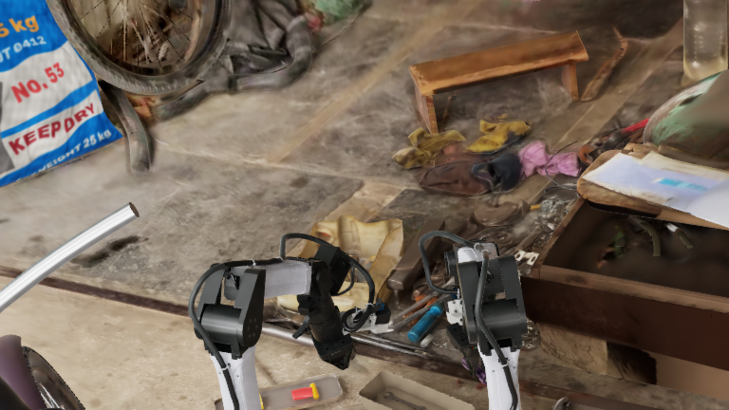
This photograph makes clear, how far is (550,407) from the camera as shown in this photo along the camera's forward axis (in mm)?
3128

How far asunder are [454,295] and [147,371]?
0.689m

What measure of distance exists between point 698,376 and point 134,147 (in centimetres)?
169.1

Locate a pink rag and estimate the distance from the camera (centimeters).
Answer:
[532,160], 393.8 centimeters

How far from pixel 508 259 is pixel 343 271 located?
0.458 meters

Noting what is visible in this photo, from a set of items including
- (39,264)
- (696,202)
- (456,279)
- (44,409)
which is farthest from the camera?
(696,202)

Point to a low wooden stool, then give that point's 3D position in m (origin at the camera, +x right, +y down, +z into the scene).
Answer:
(518, 60), at (0.371, -0.348, 4.190)

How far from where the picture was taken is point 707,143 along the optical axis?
3360mm

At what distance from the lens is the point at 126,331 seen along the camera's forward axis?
3.557 meters

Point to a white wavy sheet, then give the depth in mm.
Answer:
(709, 187), 3233 mm

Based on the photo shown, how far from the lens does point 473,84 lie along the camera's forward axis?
412.8 centimetres

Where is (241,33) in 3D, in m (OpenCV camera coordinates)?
(-0.333, -0.464, 4.718)

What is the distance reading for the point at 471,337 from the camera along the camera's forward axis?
2.671m

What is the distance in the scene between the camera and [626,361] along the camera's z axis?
10.350ft

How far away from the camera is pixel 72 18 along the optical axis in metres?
4.269

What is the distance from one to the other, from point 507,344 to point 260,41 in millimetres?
2149

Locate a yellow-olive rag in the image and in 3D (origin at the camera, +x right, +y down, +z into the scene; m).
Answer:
[420, 156], at (0.130, -0.113, 4.025)

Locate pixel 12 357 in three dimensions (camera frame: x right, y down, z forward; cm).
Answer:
(-51.0, 22.1, 252.7)

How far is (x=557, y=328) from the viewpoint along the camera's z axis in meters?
3.202

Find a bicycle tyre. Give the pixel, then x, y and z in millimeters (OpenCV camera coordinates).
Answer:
(86, 48), at (-684, -384, 4292)

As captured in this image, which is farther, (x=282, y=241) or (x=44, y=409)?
(x=282, y=241)

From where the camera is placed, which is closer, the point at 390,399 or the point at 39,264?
the point at 39,264
